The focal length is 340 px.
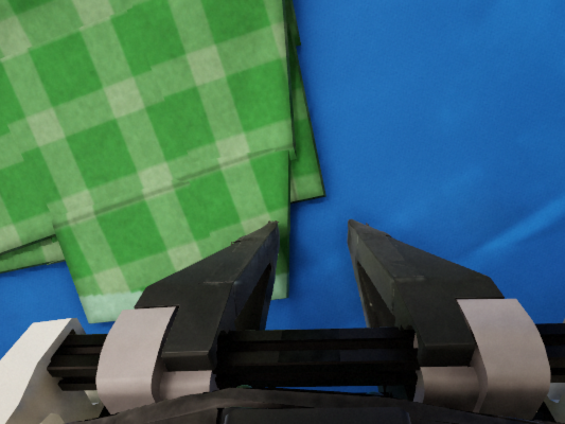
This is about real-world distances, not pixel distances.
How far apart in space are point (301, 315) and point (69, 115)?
0.146 meters

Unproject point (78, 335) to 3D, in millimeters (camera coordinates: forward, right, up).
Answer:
(92, -53, -32)

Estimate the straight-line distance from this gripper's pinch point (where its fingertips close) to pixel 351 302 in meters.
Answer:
0.047

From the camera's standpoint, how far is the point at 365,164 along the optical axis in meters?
0.165

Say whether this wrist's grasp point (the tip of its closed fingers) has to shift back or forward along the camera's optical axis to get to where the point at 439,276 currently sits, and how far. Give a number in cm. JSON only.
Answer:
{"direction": "back", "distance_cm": 7.7}

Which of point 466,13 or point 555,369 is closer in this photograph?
point 555,369

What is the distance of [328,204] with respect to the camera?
169mm

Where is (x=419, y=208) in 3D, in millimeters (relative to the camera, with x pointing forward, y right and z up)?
(166, 67, 2)

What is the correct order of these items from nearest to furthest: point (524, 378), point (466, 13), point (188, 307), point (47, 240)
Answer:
point (524, 378), point (188, 307), point (466, 13), point (47, 240)

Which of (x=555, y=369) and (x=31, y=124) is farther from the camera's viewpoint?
(x=31, y=124)

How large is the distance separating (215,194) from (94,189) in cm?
5.7

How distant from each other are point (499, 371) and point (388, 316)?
58 millimetres

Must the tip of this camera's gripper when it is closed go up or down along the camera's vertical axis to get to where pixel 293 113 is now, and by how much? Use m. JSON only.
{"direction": "up", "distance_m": 0.051}

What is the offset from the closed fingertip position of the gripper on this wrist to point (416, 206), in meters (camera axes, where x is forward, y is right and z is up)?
(0.003, 0.052, 0.010)

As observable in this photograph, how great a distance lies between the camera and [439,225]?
0.544 feet

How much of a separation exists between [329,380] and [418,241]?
0.346ft

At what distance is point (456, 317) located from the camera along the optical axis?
0.074 metres

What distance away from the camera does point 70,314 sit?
0.611 feet

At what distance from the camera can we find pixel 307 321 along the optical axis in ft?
0.582

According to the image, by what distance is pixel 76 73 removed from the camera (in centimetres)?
15.8

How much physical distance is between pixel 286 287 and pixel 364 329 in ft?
0.287

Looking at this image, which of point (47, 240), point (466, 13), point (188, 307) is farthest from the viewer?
point (47, 240)

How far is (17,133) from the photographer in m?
0.165

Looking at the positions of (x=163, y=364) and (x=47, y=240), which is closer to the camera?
(x=163, y=364)

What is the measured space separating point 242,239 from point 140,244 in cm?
6.3

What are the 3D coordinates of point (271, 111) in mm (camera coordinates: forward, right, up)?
(155, -5, 45)

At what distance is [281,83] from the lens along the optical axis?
153 mm
